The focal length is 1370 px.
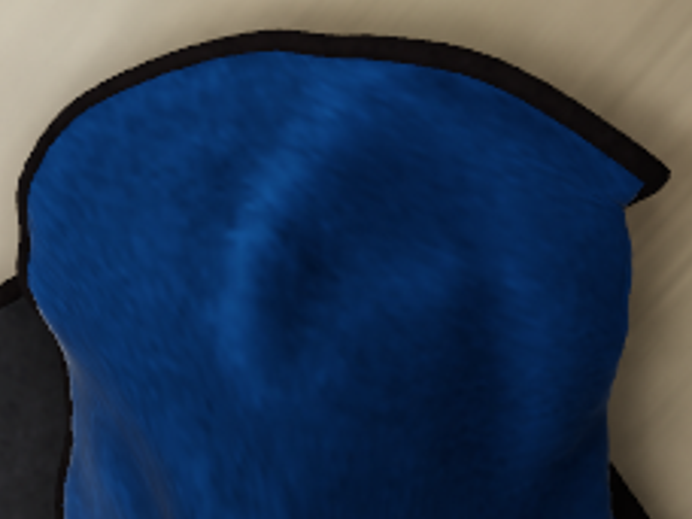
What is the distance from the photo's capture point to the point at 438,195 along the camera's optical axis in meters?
0.27

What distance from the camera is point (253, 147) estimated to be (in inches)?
10.45

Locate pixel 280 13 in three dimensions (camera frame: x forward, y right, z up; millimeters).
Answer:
(293, -14, 53)

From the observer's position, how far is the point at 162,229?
26.5 centimetres

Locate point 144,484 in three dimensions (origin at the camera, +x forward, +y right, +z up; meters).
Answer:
(0.263, -0.038, -0.043)

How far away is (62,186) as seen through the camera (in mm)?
277

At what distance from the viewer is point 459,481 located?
27.3cm

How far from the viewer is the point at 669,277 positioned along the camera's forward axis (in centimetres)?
31.0

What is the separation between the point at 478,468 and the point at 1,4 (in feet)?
0.46

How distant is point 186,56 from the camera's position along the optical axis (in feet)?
0.90

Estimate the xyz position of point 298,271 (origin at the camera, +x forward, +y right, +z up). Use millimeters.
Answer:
(261, -9, -2)

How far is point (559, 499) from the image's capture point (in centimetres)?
28.8

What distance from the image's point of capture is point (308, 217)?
262mm
